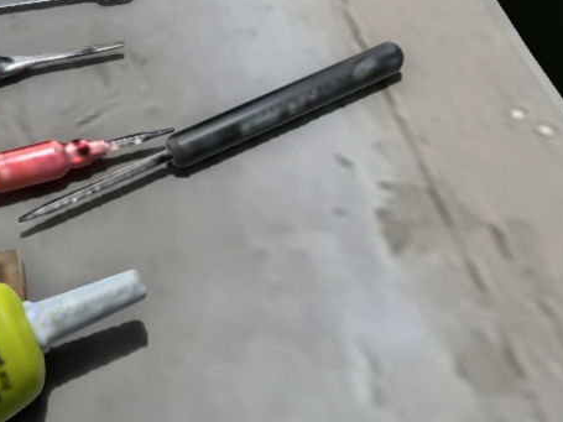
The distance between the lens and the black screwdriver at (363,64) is 0.252 metres.
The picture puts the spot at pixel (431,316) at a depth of 0.216 metres.
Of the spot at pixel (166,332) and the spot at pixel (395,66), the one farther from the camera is the spot at pixel (395,66).
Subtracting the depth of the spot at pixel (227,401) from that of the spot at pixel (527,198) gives 0.036 metres.
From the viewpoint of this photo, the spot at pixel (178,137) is 0.235 metres away.
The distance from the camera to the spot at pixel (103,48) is 0.261 metres.
